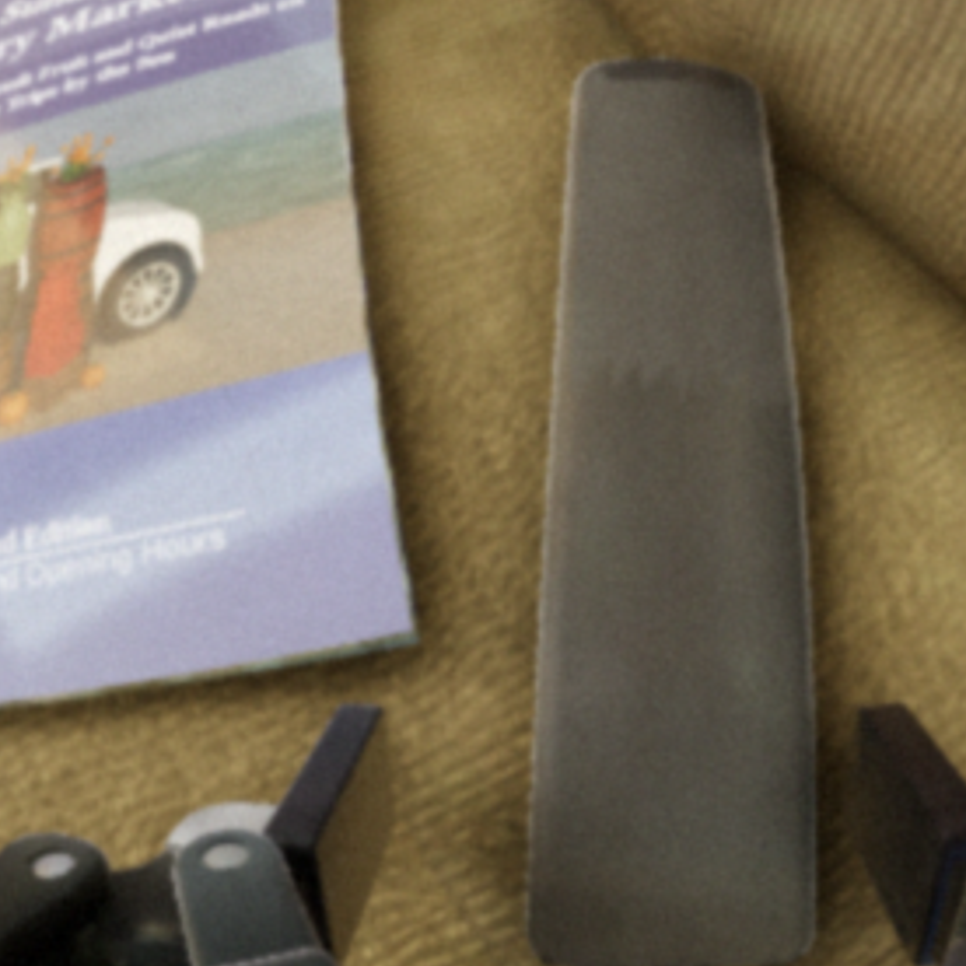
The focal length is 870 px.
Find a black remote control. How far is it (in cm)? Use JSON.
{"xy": [708, 834], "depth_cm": 12.0}
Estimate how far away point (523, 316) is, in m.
0.180
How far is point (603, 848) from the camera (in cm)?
11.9
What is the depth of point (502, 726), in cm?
14.3
